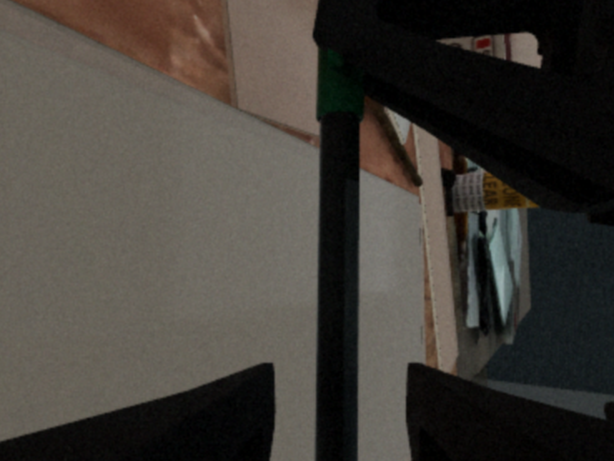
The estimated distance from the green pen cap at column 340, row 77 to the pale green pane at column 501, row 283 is 0.70 m.
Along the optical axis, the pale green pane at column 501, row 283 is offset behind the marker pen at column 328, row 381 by 0.61 m.
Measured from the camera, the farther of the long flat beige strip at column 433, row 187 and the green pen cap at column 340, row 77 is the long flat beige strip.
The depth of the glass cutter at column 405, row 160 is 0.38 m.
